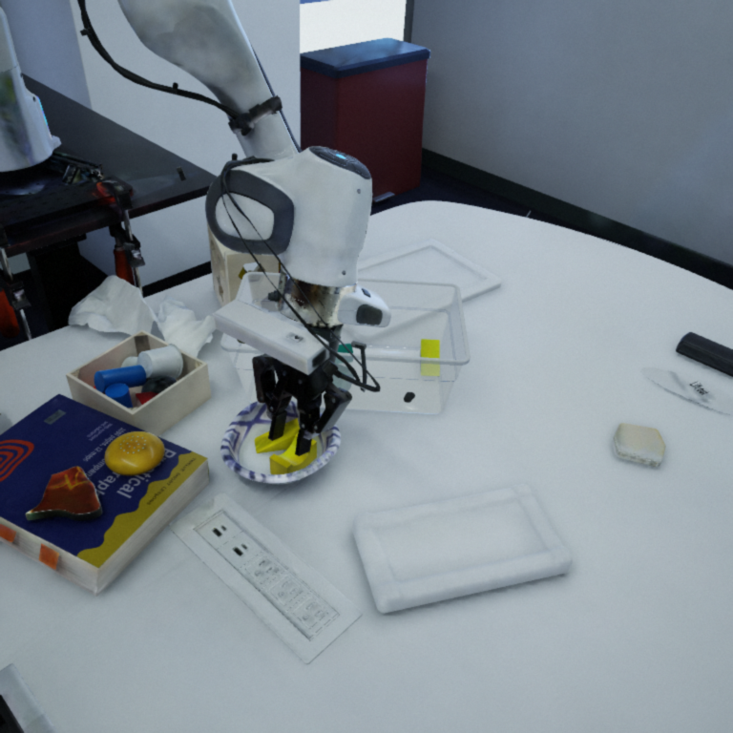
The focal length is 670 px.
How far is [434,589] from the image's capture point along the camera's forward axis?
2.320ft

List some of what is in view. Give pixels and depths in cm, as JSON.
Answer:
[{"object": "crumpled white sheet", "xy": [127, 300], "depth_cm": 108.2}, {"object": "white power sockets", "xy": [254, 552], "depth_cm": 75.7}, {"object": "white rectangular slab", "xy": [427, 545], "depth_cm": 75.7}, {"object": "toy bun", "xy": [143, 446], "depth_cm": 79.3}, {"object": "reddish-brown toy food", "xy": [67, 488], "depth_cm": 74.4}]

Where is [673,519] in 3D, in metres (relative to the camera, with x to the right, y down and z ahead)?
(0.380, 0.190, 0.829)

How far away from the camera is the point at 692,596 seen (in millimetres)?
743

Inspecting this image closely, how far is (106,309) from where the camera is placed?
1.094 meters

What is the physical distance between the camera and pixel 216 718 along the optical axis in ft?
2.018

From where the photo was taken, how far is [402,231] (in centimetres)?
141.4

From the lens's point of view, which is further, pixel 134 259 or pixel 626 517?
pixel 134 259

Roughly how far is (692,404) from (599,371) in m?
0.141

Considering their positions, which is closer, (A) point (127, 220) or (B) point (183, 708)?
(B) point (183, 708)

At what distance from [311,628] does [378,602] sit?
7.3 centimetres

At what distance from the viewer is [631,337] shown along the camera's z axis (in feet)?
3.750

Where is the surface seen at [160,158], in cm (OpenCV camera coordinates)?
(-39.0, -39.3, 126.9)

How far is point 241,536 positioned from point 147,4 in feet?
1.871

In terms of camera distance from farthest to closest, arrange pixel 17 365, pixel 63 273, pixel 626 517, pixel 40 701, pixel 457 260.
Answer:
1. pixel 457 260
2. pixel 63 273
3. pixel 17 365
4. pixel 626 517
5. pixel 40 701

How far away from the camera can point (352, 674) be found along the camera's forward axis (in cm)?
65.4

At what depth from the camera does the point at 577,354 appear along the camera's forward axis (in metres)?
1.095

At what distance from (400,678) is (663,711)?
0.831 feet
